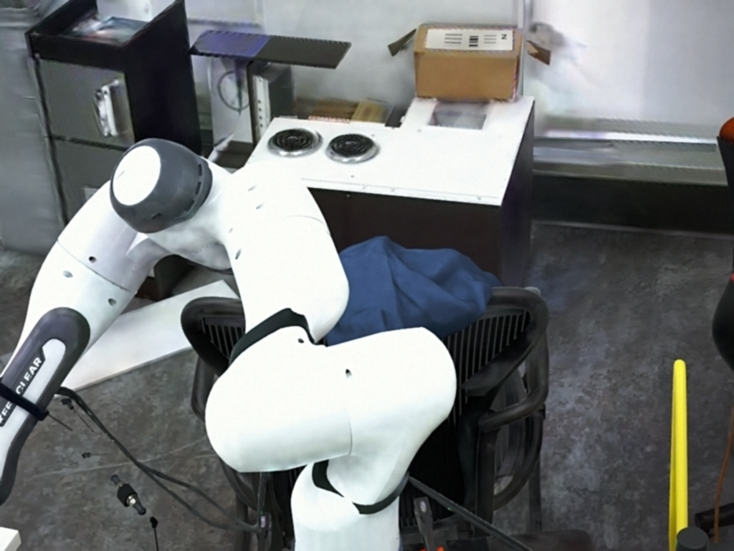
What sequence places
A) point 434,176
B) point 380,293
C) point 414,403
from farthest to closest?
point 434,176 → point 380,293 → point 414,403

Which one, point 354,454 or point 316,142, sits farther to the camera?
point 316,142

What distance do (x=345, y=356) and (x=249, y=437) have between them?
0.123m

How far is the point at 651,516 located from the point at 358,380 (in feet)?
5.741

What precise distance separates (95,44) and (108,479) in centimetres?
98.2

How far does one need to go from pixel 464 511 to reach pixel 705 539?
1.199 ft

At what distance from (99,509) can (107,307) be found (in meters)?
1.518

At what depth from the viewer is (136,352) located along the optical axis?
3.528 metres

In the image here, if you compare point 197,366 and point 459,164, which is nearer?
point 197,366

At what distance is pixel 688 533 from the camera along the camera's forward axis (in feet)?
4.278

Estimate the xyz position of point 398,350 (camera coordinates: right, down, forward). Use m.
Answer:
(0.031, 0.073, 1.421)

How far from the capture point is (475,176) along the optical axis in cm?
326.8

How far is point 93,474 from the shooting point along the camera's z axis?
3186mm

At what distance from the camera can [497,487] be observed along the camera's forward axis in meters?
2.451

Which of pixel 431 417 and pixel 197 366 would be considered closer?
pixel 431 417

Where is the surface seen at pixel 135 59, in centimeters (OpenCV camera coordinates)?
(-53.2, -49.6, 337.6)

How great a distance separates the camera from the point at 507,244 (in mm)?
3338

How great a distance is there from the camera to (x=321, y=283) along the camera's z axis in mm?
1473

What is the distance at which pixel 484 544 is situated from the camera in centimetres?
182.1

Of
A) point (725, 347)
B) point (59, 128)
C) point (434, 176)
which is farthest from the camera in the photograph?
point (59, 128)

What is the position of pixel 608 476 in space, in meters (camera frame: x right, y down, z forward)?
(0.512, 0.426, 3.105)

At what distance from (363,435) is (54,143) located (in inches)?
90.90

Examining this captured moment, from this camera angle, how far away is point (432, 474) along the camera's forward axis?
7.774 feet
